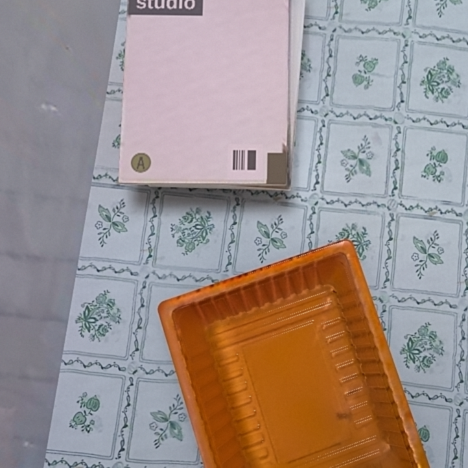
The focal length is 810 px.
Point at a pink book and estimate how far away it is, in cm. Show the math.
Location: (179, 11)
Opposite edges: (123, 71), (287, 74)
Size in pixels = √((287 − 123)² + (74 − 71)²) = 164 px
True size ≈ 16.6 cm
Distance = focal length × true size / size in pixels = 810 × 16.6 / 164 = 82.0 cm
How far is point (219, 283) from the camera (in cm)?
82.0
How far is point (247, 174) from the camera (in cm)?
80.5
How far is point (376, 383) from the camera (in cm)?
83.6
